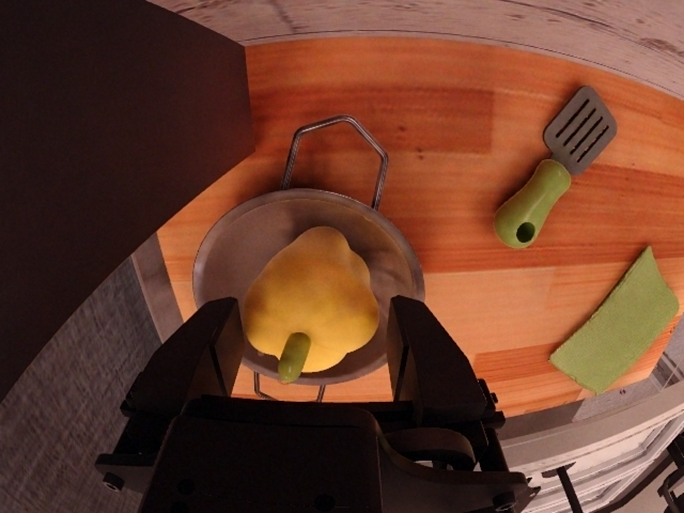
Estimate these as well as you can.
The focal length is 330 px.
Does the direction the gripper faces take it within 30 mm of point (x=234, y=198)? Answer yes or no.
no
How much left-right adjustment before the fingers are lined up with the green cloth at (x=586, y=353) (millimeters)? Answer in a sentence.
It comes to 186 mm right.
left/right + up/down from the gripper axis to point (x=644, y=146)
(Unit: millimeters) Answer in a sentence.
The offset is 183 mm right and 70 mm up.
Distance from the end of the fingers to point (x=130, y=271), please. (Unit: millimeters) Tell me briefly.
128 mm, roughly.
What forward distance along the tool axis separates the fingertips from point (x=644, y=146) (millimeters)? Tell me briefly.
Looks like 51 mm.
How far is the green cloth from me, looking through this camera (millimeters)? Tell me briefly.
189 mm or so.
